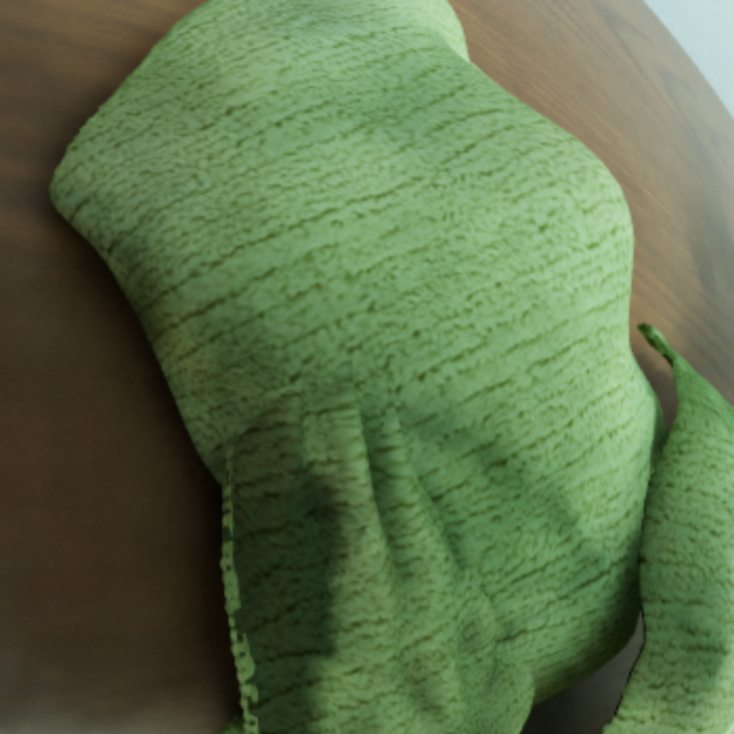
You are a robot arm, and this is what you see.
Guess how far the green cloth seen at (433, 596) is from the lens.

about 103 mm

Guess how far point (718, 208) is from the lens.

about 408 mm

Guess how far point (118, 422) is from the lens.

about 108 mm

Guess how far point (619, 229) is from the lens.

about 108 mm

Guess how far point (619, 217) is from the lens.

about 108 mm

